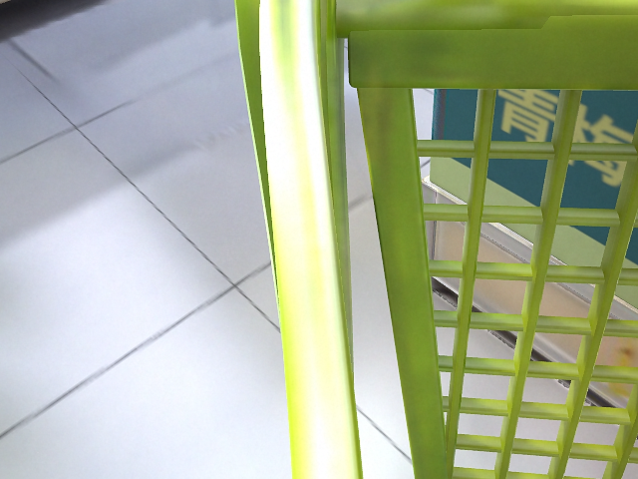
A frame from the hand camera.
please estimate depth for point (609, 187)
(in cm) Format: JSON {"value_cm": 63.7}
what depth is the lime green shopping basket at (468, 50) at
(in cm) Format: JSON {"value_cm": 17.4}
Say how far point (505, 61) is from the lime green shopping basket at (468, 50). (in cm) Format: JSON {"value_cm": 1.1}
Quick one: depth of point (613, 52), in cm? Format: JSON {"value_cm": 16.9}
